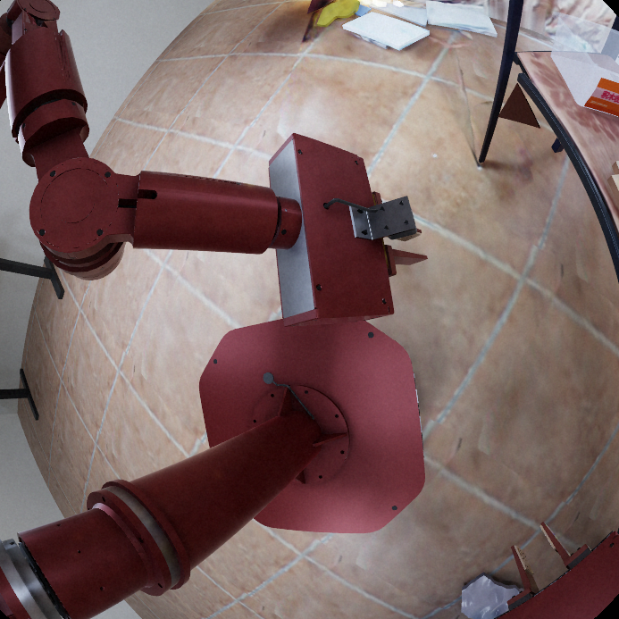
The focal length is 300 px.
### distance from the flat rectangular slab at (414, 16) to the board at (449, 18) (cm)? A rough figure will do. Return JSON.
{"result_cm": 18}

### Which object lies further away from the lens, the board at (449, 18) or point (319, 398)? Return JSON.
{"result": "board at (449, 18)"}

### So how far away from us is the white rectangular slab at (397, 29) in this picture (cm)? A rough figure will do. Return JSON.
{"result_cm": 86}

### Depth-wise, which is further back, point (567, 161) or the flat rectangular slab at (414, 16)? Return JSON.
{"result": "flat rectangular slab at (414, 16)"}

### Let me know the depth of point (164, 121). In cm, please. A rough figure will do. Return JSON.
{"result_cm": 136}

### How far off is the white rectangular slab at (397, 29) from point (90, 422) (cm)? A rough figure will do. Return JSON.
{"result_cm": 265}

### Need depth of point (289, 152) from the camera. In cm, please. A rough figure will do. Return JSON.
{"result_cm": 20}

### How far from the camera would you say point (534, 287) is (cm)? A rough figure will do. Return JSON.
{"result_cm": 69}

